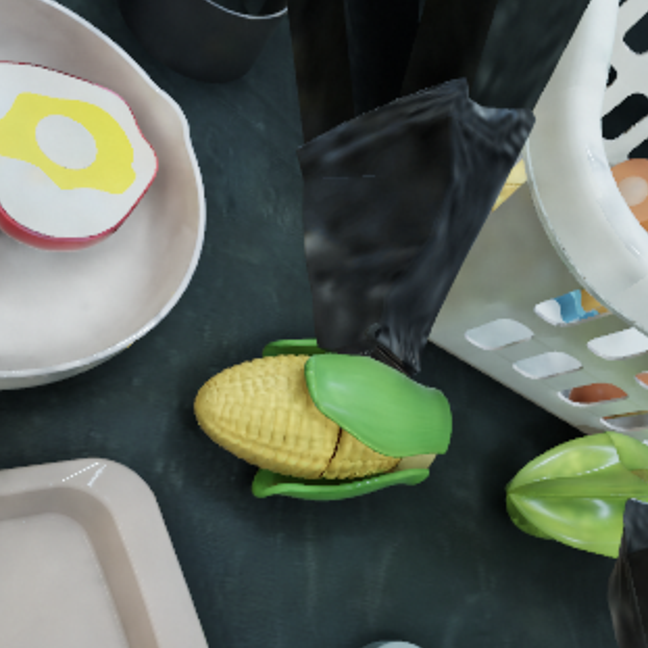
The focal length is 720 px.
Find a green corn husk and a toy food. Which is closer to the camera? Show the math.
Green corn husk: pixel (405, 411), depth ≈ 22.0 cm
Toy food: pixel (30, 128), depth ≈ 19.4 cm
Depths: 19.4 < 22.0
Closer: toy food
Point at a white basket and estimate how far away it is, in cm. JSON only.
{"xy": [513, 292], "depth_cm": 23.1}
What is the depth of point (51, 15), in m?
0.205
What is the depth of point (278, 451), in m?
0.211
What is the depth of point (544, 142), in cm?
18.5
